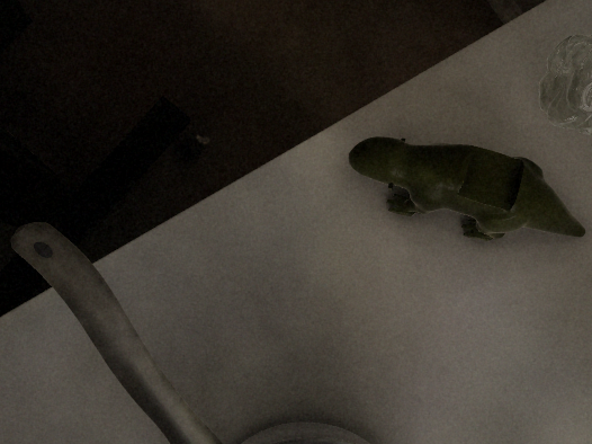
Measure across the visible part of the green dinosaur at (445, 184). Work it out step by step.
Real size ~ 14.2 cm
Opposite edges: (350, 163), (572, 214)
Size in the image = sqrt((572 - 350)**2 + (214 - 163)**2) = 228 px
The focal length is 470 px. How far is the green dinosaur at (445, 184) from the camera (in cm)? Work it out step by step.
Depth = focal length * real size / size in the image = 470 * 14.2 / 228 = 29.3 cm
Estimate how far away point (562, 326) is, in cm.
32.5
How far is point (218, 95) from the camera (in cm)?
112.8
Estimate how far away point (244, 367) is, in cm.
32.0
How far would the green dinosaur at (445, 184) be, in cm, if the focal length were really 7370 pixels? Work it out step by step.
Depth = focal length * real size / size in the image = 7370 * 14.2 / 228 = 459.0 cm
